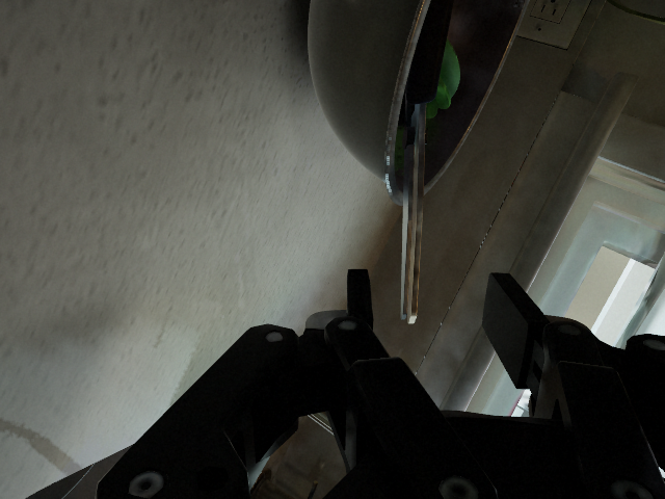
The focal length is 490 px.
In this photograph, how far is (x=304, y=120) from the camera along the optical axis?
0.972ft

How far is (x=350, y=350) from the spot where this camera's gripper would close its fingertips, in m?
0.066

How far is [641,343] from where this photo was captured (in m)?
0.120

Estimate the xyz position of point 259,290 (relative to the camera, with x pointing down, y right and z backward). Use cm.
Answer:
(3.0, -5.3, -35.0)

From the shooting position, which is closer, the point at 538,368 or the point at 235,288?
the point at 538,368

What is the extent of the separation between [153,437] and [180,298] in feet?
0.609

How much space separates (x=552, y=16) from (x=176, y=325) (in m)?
0.543

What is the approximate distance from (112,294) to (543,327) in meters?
0.178

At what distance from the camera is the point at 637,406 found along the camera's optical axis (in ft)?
0.399

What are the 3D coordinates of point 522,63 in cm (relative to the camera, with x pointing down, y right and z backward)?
(-22.0, 22.4, -57.4)

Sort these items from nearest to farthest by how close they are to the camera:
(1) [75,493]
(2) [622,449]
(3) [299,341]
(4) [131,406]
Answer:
1. (2) [622,449]
2. (3) [299,341]
3. (4) [131,406]
4. (1) [75,493]

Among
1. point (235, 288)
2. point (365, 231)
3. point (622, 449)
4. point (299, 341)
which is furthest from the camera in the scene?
point (365, 231)

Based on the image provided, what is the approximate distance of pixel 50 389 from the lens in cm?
20.9

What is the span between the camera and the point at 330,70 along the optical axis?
21.8cm

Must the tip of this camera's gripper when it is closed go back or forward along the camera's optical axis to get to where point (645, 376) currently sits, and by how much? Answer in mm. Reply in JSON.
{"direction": "back", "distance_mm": 56}

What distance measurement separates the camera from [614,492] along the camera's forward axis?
0.240ft

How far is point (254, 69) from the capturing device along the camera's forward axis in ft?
0.759

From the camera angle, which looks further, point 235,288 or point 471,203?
point 471,203

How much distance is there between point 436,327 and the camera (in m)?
0.600

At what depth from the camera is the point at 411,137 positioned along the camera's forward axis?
240 mm

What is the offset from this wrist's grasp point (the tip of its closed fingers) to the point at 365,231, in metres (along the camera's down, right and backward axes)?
(-0.036, 0.002, -0.344)

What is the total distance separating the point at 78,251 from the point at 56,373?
60mm

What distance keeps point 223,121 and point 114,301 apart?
0.097m

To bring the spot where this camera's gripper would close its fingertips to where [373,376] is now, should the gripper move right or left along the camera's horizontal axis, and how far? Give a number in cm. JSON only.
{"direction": "left", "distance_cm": 2.5}

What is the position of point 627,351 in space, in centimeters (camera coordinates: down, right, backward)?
(2.6, 7.3, -12.1)

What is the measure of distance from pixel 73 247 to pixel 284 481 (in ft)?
1.895

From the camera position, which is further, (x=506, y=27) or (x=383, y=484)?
(x=506, y=27)
